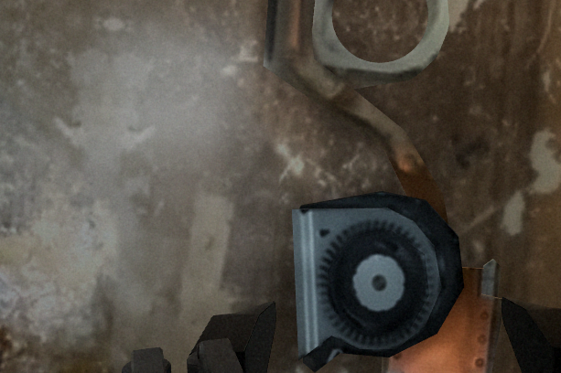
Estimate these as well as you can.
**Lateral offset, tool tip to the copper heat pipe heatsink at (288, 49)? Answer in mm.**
left by 32

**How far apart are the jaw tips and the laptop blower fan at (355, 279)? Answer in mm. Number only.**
21

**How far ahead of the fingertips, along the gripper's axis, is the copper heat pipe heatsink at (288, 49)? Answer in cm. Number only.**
2.6

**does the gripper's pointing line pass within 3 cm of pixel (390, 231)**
yes

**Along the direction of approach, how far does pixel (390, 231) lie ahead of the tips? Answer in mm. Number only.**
19

